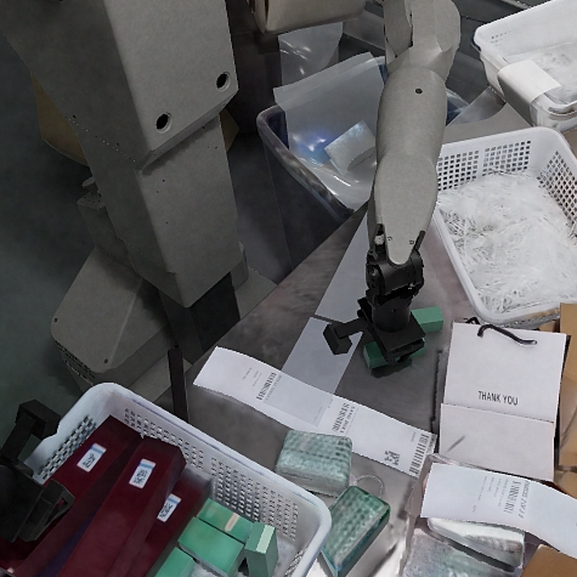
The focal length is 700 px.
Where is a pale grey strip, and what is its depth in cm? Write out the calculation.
Pixel: (314, 356)
Opposite edges: (289, 356), (339, 380)
Size in pixels = sqrt((339 - 289)^2 + (380 - 356)^2) = 55 px
Actual size ≈ 9.4 cm
Distance from the camera = focal length * actual size / size in pixels = 700 * 9.4 / 55 = 119.6 cm
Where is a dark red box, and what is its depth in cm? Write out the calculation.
Pixel: (111, 524)
Opposite edges: (97, 512), (144, 541)
Size in pixels = sqrt((144 - 97)^2 + (541 - 512)^2) = 55 px
Actual size ≈ 7.5 cm
Distance from the camera = focal length * actual size / size in pixels = 700 * 7.5 / 55 = 95.5 cm
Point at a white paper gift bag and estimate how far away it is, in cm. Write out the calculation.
Pixel: (513, 368)
Opposite edges: (493, 469), (514, 329)
Size in pixels = sqrt((514 - 493)^2 + (469 - 329)^2) = 142 px
Actual size ≈ 19.9 cm
Distance from the camera = focal length * actual size / size in pixels = 700 * 19.9 / 142 = 98.1 cm
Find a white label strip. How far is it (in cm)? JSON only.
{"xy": [532, 512], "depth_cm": 86.7}
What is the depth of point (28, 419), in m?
0.79
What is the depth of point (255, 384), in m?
1.13
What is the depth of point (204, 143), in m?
1.20
